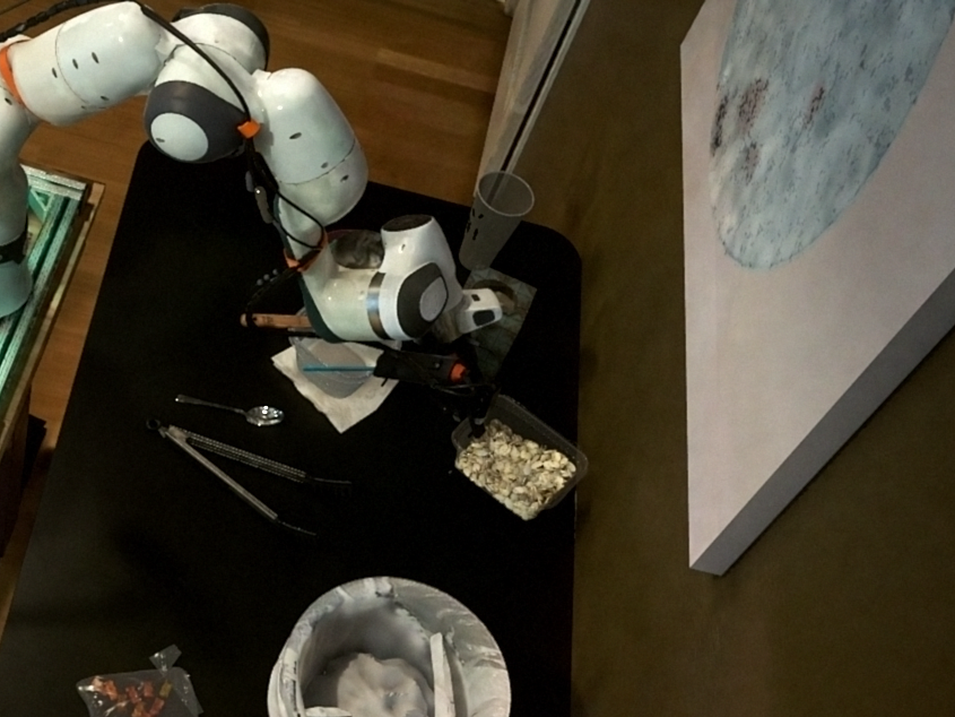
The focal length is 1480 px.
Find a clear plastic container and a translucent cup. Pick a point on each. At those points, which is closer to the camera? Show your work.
Clear plastic container: at (469, 468), depth ≈ 213.6 cm
Translucent cup: at (511, 207), depth ≈ 250.4 cm
Depths: 213.6 < 250.4
Closer to the camera: clear plastic container
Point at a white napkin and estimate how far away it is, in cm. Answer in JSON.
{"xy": [375, 394], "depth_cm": 234.1}
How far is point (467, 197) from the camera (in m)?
3.67
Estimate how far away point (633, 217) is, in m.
2.38
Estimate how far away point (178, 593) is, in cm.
206.2
